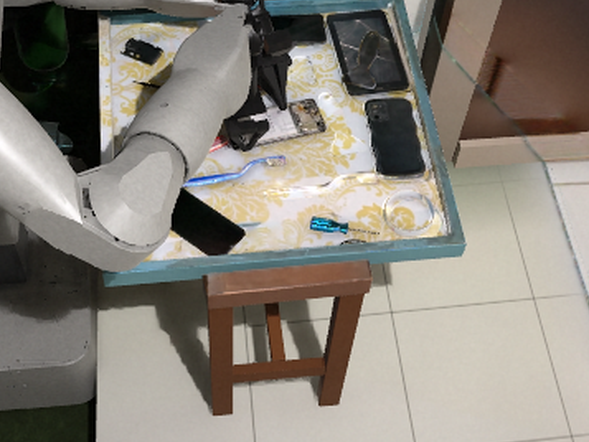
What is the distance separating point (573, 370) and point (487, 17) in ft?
2.365

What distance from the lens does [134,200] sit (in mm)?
1081

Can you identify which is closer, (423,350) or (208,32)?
(208,32)

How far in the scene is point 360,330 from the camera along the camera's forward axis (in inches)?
77.44

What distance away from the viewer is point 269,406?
6.112 ft

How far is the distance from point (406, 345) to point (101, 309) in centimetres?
62.9

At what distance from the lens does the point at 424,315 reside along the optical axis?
1.995 metres

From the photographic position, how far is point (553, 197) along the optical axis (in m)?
2.183

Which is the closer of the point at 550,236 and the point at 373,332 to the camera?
the point at 373,332

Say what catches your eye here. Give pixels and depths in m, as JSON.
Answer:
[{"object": "dark green container", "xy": [50, 40], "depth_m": 2.022}, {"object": "dark grey phone case", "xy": [396, 124], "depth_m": 1.643}, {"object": "black tablet", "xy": [386, 73], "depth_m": 1.708}, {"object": "blue handled screwdriver", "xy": [320, 223], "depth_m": 1.510}, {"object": "blue toothbrush", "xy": [221, 178], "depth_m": 1.560}]

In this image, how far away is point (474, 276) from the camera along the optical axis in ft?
6.742

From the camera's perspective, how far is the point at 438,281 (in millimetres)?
2043

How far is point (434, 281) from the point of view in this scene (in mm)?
2043

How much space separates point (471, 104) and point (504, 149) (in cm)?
17.3

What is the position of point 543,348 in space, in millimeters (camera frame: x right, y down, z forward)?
(506, 260, 1967)

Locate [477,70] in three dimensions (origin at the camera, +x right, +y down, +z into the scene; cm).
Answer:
(37.2, -30.7, 196.9)

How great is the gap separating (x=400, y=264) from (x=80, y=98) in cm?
96.8

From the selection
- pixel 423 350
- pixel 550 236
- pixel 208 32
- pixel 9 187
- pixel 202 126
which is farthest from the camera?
pixel 550 236
